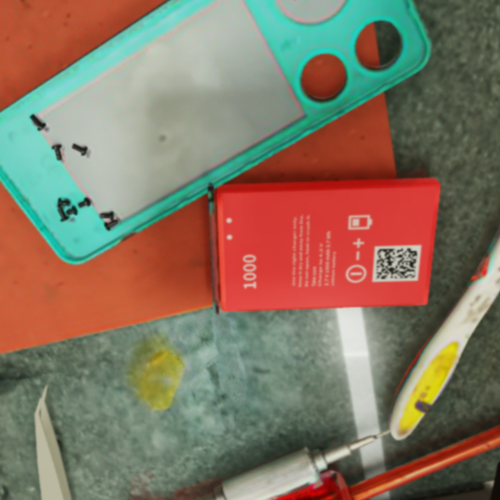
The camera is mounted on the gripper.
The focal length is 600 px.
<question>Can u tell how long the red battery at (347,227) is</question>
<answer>6.6 centimeters end to end.</answer>
